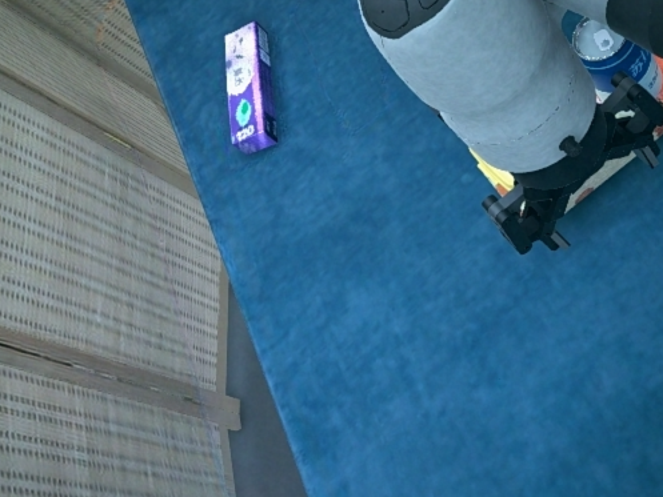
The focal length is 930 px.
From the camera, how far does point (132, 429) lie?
69.37 inches

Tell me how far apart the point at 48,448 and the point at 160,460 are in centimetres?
28.6

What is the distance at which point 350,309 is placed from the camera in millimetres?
1113

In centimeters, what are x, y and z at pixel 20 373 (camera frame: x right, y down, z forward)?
(-52.3, 21.1, 157.2)

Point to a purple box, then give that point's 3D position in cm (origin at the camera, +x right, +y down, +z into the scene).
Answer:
(255,81), at (-10.3, -22.7, 127.0)

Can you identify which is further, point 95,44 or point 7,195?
point 95,44

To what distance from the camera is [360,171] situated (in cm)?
117.2

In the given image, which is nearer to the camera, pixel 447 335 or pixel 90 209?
pixel 447 335

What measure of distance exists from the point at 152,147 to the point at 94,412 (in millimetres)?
663

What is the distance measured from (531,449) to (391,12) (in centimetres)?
59.5

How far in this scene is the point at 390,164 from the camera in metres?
1.152

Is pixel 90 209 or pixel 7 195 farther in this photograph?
pixel 90 209

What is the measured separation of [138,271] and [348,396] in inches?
36.53

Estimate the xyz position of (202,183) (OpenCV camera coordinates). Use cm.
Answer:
(-18.2, -9.2, 131.2)

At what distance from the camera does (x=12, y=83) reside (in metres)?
1.704

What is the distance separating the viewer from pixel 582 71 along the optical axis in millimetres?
569

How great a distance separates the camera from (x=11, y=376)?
155.2cm

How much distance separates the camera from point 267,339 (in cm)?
116.4
